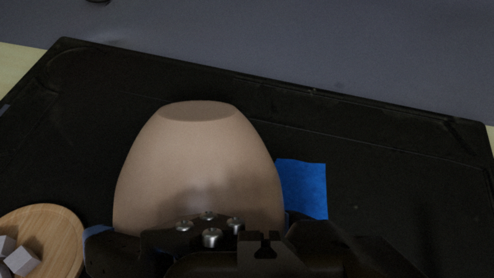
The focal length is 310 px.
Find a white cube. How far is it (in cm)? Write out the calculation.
Position in the image: (24, 256)
Opposite edges: (13, 251), (31, 271)
Span in the image = sqrt((31 - 13)^2 + (271 - 251)^2) = 27 px
True span ≈ 1.4 cm
Depth = focal length * true span / span in the image = 310 * 1.4 / 27 = 16.1 cm
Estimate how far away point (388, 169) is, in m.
0.21
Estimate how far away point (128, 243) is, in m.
0.11
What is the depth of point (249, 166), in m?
0.12
